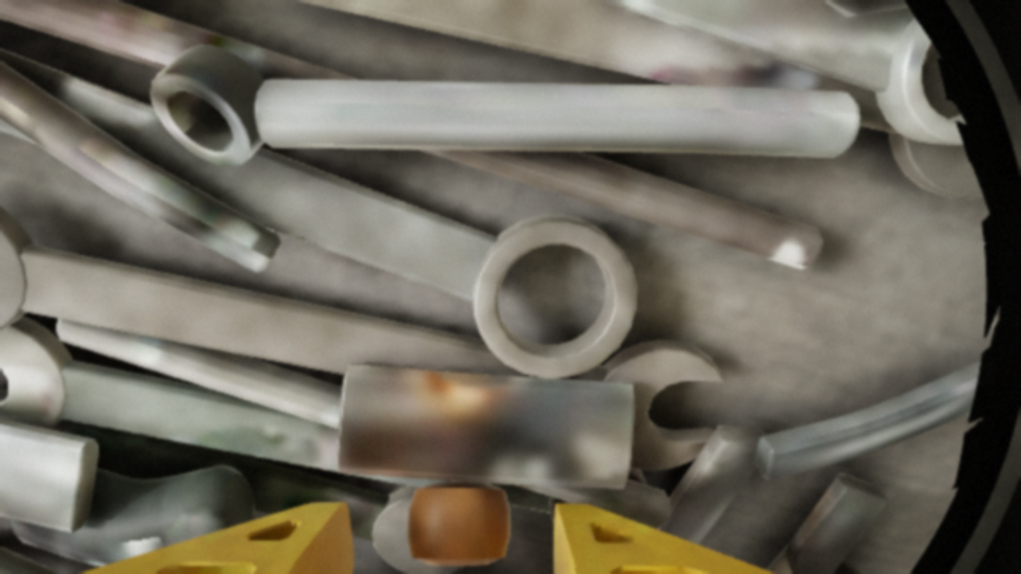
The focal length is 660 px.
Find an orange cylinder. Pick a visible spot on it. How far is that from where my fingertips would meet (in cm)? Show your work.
Where the fingertips would meet: pixel (449, 529), depth ≈ 10.0 cm
Orange cylinder: pixel (477, 531), depth ≈ 9.4 cm
Forward = object depth - fingertip depth = 9.4 - 10.0 = -0.6 cm
Right of the fingertips ≈ 0.5 cm
Down from the fingertips ≈ -0.2 cm
Total distance = sqrt(forward^2 + right^2 + down^2) = sqrt((-0.6)^2 + 0.5^2 + (-0.2)^2) = 0.8 cm
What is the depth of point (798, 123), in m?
0.076
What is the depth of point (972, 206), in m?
0.097
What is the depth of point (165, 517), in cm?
10.1
